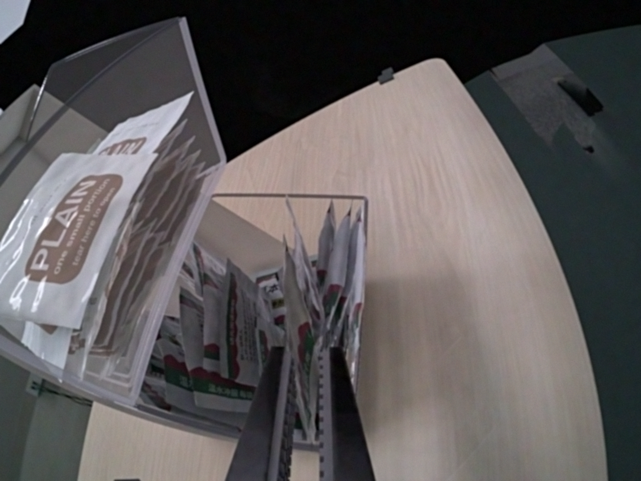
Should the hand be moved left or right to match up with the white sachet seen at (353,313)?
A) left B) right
B) right
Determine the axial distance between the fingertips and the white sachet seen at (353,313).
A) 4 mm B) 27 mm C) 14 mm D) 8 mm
B) 27 mm
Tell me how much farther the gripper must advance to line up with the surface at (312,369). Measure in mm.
10 mm
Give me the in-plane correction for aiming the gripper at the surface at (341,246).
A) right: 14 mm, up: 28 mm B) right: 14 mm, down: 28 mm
A) right: 14 mm, up: 28 mm
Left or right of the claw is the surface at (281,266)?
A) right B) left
B) left
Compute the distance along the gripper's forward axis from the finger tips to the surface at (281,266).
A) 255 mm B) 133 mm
B) 133 mm
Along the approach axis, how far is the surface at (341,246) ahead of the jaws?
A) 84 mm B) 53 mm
B) 53 mm
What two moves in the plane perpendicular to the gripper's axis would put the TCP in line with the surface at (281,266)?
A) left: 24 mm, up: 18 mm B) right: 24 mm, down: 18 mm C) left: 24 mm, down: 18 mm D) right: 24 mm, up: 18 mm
C) left: 24 mm, down: 18 mm
